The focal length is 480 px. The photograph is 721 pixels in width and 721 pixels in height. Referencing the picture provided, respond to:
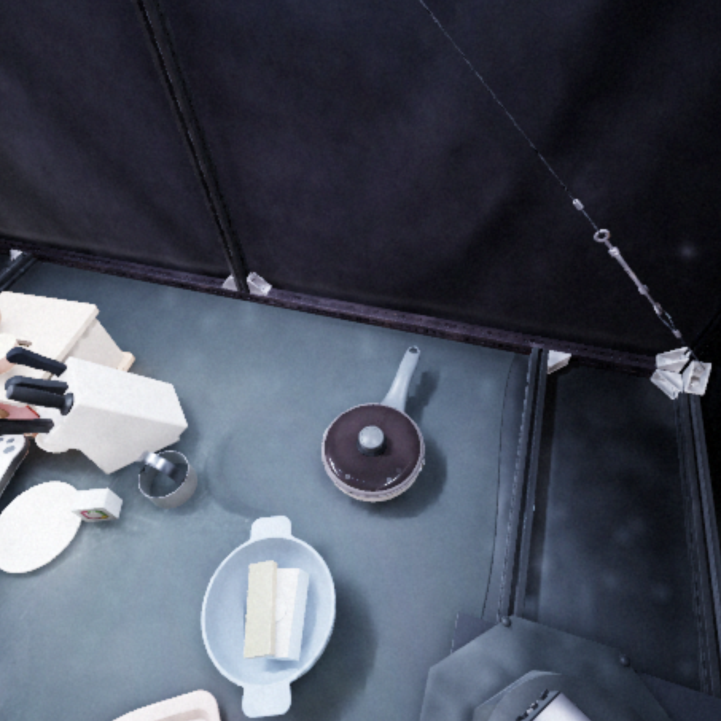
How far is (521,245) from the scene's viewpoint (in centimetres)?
53.8

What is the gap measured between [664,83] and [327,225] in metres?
0.362

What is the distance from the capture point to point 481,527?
0.509 metres

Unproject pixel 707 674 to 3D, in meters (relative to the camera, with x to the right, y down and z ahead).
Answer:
(0.286, 0.259, 0.414)

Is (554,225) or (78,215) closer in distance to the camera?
(554,225)

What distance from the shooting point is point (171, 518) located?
53.5cm

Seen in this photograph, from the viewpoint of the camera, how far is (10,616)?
484 millimetres

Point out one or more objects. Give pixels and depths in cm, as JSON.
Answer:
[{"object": "white dish", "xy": [27, 540], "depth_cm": 52.6}, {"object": "blue bowl", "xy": [220, 634], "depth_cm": 44.1}]

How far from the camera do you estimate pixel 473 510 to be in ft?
1.709

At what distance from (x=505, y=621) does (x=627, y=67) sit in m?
0.467

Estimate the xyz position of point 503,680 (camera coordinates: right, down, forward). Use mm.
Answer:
(116, 260, 403)

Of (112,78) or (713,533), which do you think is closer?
(713,533)

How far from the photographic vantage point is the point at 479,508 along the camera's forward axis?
521 millimetres

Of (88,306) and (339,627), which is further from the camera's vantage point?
(88,306)

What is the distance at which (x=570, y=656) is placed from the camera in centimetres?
40.9

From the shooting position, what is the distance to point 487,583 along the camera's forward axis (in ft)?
1.566

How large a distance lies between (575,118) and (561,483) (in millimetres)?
366

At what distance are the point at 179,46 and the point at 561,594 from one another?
2.157 feet
